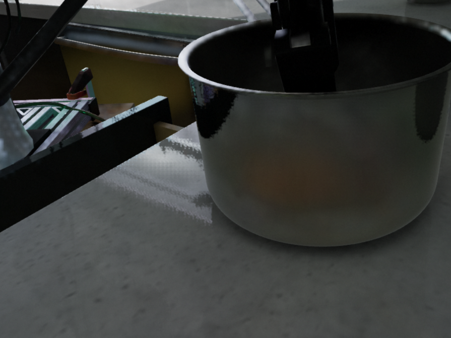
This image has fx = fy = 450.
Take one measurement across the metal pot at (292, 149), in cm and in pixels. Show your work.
Physical size ≈ 14.5 cm
Edges: (192, 97), (442, 149)
Apparent size = √((442 − 192)² + (149 − 97)²) = 255 px
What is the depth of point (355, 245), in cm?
27.2
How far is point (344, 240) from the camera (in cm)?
25.7
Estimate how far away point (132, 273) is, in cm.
26.8
